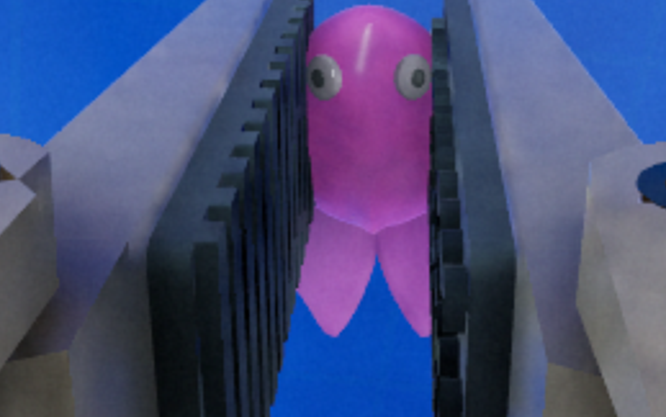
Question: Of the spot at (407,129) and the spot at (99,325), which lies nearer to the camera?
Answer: The spot at (99,325)

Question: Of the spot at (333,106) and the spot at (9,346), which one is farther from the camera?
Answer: The spot at (333,106)

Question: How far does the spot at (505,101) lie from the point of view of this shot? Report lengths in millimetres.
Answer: 66 millimetres

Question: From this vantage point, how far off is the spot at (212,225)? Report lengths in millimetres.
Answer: 52 millimetres

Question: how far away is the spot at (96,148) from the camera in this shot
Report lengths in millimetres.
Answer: 60 millimetres

